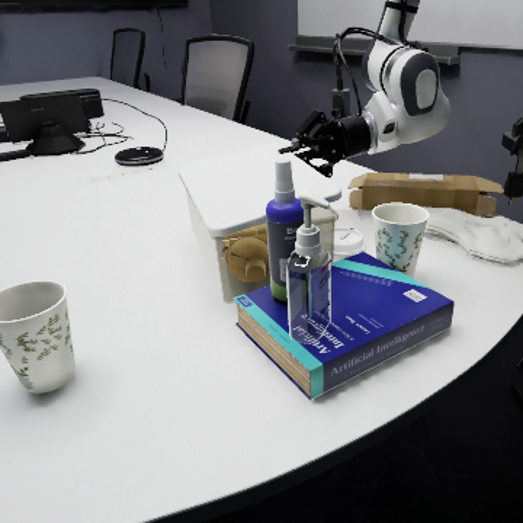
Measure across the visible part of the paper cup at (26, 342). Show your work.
True size ≈ 12.7 cm
Opposite edges: (19, 283), (32, 391)
Size in pixels = √((32 − 19)² + (391 − 283)²) = 109 px
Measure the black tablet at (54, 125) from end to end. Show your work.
True size ≈ 23.5 cm
Opposite edges: (7, 130), (85, 123)
Size in pixels = √((85 − 7)² + (130 − 123)²) = 78 px
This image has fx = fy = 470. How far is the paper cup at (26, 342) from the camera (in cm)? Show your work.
Depth = focal length × true size / size in pixels = 470 × 12.7 / 109 = 54.8 cm
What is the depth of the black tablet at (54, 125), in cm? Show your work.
Depth = focal length × true size / size in pixels = 470 × 23.5 / 78 = 141.6 cm
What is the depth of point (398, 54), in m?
0.883
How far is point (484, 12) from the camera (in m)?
1.916
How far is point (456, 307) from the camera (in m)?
0.704
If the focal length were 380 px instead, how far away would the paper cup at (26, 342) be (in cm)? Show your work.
Depth = focal length × true size / size in pixels = 380 × 12.7 / 109 = 44.3 cm
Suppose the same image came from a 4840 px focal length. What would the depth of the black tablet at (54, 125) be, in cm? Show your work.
Depth = focal length × true size / size in pixels = 4840 × 23.5 / 78 = 1458.2 cm
